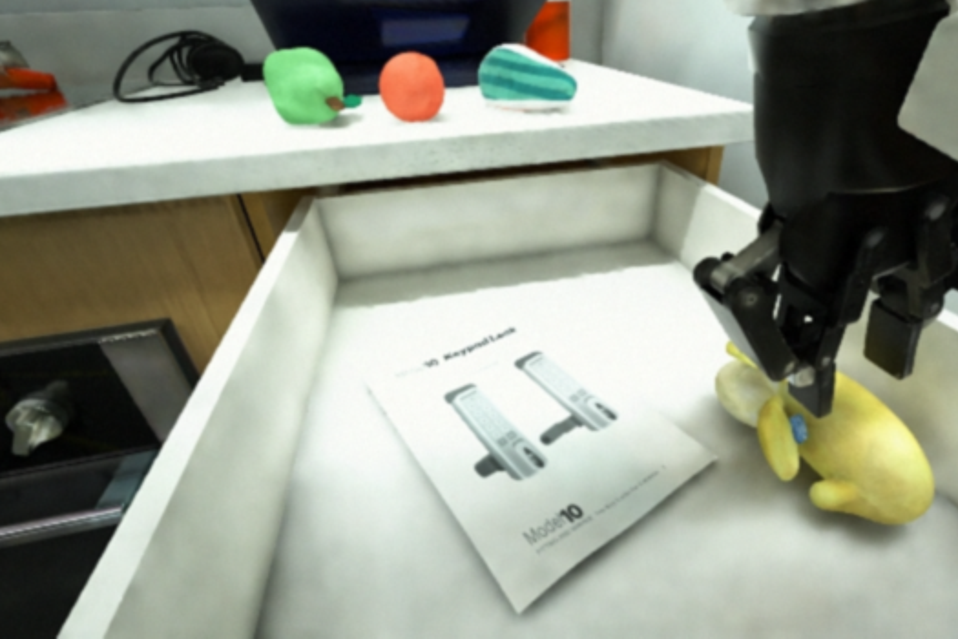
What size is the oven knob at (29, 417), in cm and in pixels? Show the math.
Real span ≈ 3.9 cm
Edge pixels: (19, 401), (45, 440)
Span in pixels = √((45 − 19)² + (440 − 401)²) = 47 px
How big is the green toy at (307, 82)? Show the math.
Real span ≈ 6.0 cm
Edge pixels: (271, 99), (335, 70)
Span in pixels = √((335 − 271)² + (99 − 70)²) = 70 px
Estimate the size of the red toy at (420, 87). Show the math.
Real span ≈ 5.3 cm
Edge pixels: (379, 87), (444, 87)
Span in pixels = 444 − 379 = 65 px
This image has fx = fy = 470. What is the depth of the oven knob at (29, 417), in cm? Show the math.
Distance = focal length × real span ÷ span in pixels = 470 × 3.9 ÷ 47 = 39.0 cm
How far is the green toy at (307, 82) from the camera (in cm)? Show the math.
Distance = focal length × real span ÷ span in pixels = 470 × 6.0 ÷ 70 = 40.3 cm
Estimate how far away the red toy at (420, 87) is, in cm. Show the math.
Distance = focal length × real span ÷ span in pixels = 470 × 5.3 ÷ 65 = 38.3 cm
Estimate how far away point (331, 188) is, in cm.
70.5
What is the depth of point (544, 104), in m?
0.424
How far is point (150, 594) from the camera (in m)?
0.158
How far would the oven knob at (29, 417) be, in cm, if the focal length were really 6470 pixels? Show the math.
Distance = focal length × real span ÷ span in pixels = 6470 × 3.9 ÷ 47 = 536.9 cm
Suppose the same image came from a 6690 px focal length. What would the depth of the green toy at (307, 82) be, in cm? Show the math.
Distance = focal length × real span ÷ span in pixels = 6690 × 6.0 ÷ 70 = 573.4 cm
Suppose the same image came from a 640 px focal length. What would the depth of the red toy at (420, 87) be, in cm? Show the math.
Distance = focal length × real span ÷ span in pixels = 640 × 5.3 ÷ 65 = 52.2 cm
